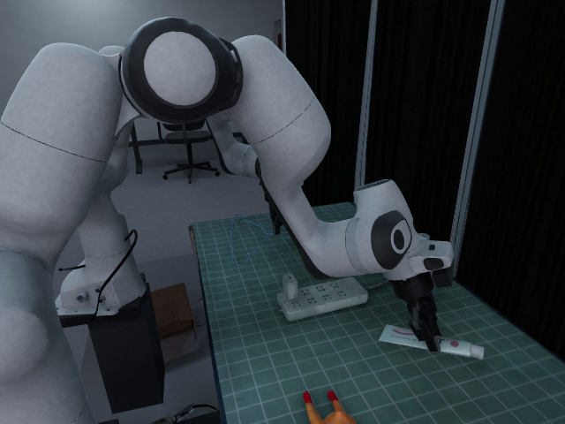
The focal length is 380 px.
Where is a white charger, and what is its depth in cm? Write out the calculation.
Position in the image: (289, 283)
Edge pixels: (290, 273), (290, 299)
Span in the image = 299 - 273 = 26 px
Physical span: about 6.6 cm
Depth = focal length * physical span / span in the image = 380 * 6.6 / 26 = 96.5 cm
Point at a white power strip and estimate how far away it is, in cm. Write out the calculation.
Position in the image: (313, 305)
Edge pixels: (279, 308), (364, 287)
Span in the image = sqrt((364 - 279)^2 + (308 - 287)^2) = 88 px
Physical span: about 23.5 cm
Depth = focal length * physical span / span in the image = 380 * 23.5 / 88 = 101.5 cm
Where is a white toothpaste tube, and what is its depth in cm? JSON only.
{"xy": [389, 334], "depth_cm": 77.1}
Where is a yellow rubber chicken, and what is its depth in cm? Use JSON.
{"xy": [313, 416], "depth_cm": 64.6}
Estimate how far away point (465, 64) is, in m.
1.156
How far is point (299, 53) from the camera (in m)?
1.953
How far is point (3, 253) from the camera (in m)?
0.424
